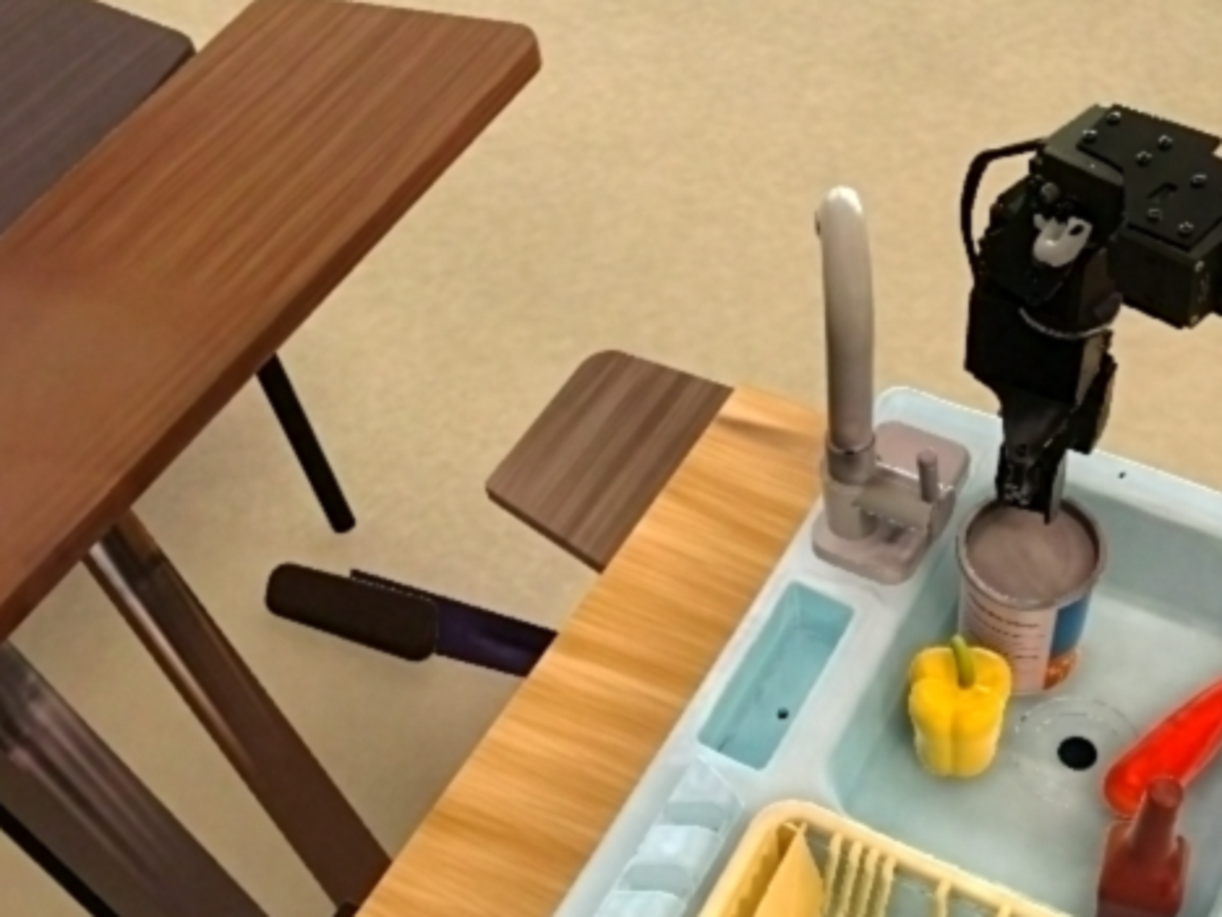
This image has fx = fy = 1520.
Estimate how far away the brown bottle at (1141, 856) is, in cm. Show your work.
Physical size: about 3.3 cm
Endpoints: (1104, 849), (1187, 866)
Size in the image = sqrt((1187 - 1104)^2 + (866 - 849)^2) = 85 px
Depth = focal length * physical size / size in the image = 1520 * 3.3 / 85 = 59.0 cm
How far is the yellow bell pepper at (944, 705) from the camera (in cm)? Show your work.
Physical size: about 4.2 cm
Endpoints: (908, 705), (1005, 705)
Size in the image = 1005 - 908 = 97 px
Depth = focal length * physical size / size in the image = 1520 * 4.2 / 97 = 65.8 cm
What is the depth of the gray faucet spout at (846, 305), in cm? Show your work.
Physical size: about 12.9 cm
Endpoints: (841, 188), (854, 485)
Size in the image = sqrt((854 - 841)^2 + (485 - 188)^2) = 297 px
Depth = focal length * physical size / size in the image = 1520 * 12.9 / 297 = 66.0 cm
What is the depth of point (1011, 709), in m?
0.724
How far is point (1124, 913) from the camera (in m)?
0.628
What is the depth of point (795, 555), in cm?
71.1
